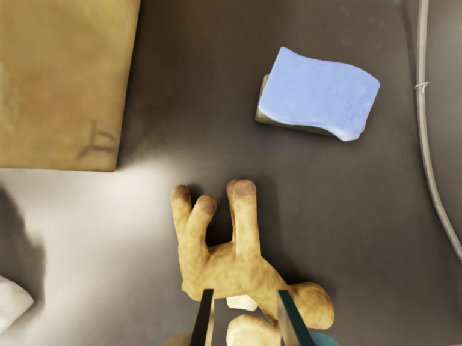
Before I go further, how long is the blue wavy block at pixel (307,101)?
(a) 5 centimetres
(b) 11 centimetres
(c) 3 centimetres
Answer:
(b)
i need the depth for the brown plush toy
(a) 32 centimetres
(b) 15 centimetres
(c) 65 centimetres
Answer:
(b)
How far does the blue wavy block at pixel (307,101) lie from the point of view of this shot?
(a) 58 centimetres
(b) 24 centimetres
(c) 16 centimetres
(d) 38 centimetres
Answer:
(c)
